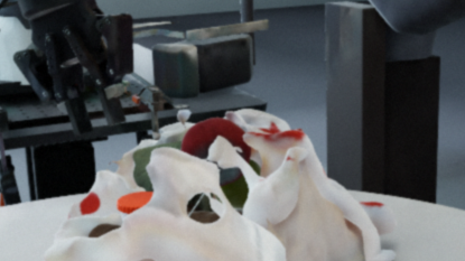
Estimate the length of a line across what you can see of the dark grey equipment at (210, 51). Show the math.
Actual size ≈ 11.0 cm
Opposite edges: (207, 28), (216, 89)
Size in pixels = √((216 - 207)² + (89 - 28)²) = 62 px
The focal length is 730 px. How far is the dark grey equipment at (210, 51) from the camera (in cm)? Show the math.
Distance from the camera = focal length · actual size / size in pixels = 730 · 11.0 / 62 = 129.5 cm
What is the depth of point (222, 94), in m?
1.26
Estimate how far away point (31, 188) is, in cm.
152.6
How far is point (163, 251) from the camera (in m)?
0.62
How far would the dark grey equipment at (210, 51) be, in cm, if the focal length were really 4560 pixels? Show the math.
Distance from the camera = focal length · actual size / size in pixels = 4560 · 11.0 / 62 = 809.0 cm
